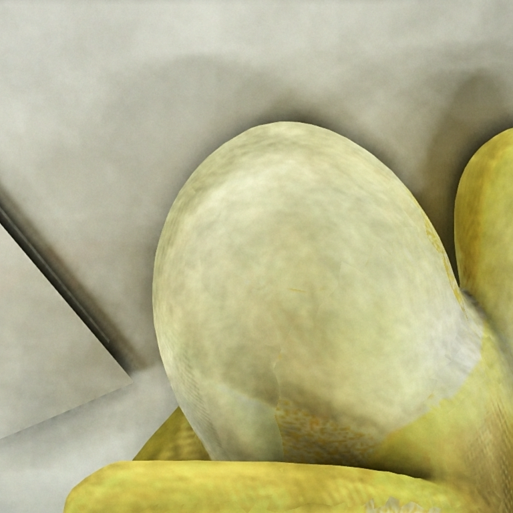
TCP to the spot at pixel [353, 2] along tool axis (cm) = 3
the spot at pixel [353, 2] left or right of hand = right
